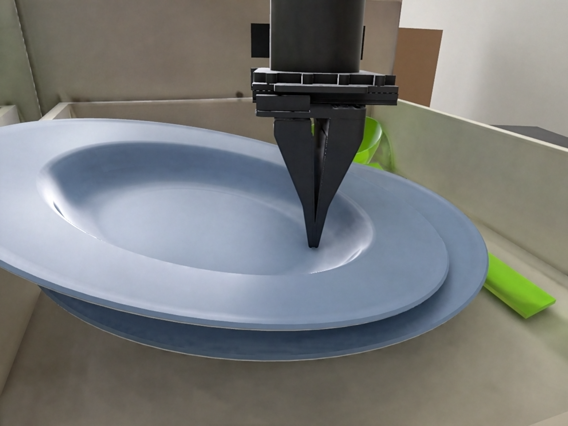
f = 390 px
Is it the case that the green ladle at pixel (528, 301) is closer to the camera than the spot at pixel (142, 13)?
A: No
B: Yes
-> B
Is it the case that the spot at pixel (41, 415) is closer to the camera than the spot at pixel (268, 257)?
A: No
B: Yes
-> B
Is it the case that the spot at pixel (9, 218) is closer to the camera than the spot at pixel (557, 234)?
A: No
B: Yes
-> B
